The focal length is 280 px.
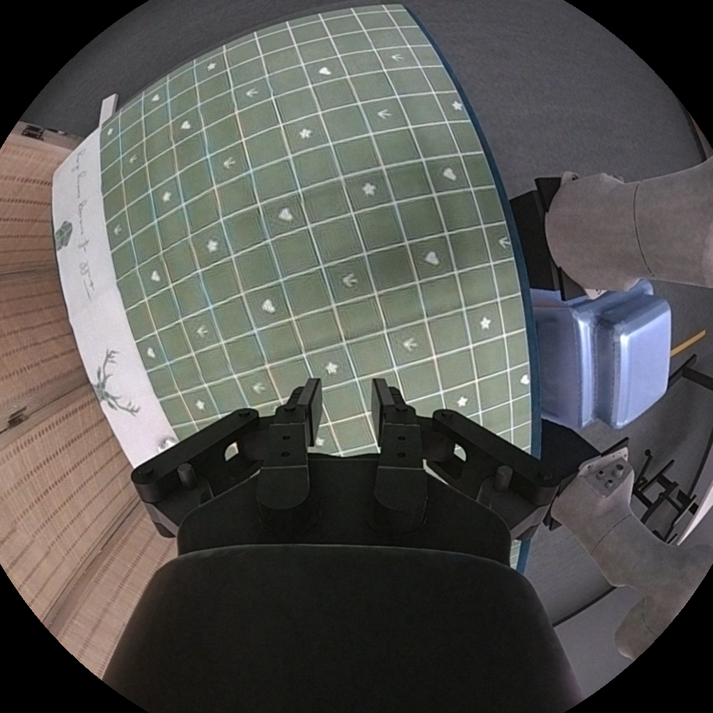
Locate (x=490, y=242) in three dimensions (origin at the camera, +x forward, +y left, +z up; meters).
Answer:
(0.297, -0.161, 0.137)

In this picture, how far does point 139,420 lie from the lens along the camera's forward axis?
1.169ft

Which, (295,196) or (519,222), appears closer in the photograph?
(295,196)

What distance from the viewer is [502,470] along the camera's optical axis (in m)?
0.07

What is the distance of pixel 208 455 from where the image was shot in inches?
3.25

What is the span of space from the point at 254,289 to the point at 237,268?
33 mm

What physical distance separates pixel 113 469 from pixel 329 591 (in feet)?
2.84

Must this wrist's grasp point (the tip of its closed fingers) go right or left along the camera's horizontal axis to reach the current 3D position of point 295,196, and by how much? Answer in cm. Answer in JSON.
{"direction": "left", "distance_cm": 6.4}

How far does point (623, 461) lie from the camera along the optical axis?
37.5 cm

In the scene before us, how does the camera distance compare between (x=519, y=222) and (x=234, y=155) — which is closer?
(x=234, y=155)

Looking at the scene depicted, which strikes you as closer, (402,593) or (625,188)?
(402,593)

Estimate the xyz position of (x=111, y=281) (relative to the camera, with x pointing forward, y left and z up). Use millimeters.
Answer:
(297, 358, 109)

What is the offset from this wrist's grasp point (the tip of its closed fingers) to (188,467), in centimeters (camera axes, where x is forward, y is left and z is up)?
(-8.2, 4.6, -1.0)

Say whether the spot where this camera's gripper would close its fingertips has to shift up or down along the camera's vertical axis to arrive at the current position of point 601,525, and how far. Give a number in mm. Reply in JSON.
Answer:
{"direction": "down", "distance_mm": 266}

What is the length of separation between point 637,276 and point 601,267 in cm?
4.9

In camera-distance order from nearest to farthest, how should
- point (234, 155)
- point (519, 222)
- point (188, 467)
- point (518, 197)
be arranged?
1. point (188, 467)
2. point (234, 155)
3. point (518, 197)
4. point (519, 222)

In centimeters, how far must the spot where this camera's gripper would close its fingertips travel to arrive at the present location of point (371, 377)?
18.8

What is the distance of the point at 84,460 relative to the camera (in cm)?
40.8

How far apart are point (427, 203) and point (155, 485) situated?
1.108 ft

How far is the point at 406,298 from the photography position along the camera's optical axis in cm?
31.5

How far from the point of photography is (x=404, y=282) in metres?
0.31

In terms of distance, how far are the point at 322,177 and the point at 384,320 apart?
0.18 m

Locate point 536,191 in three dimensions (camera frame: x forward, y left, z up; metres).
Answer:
(0.278, -0.237, 0.218)

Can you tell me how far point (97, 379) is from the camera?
337 millimetres

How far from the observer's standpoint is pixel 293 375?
33.8cm

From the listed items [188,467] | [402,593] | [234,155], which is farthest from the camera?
[234,155]

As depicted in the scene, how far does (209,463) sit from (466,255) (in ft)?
1.06
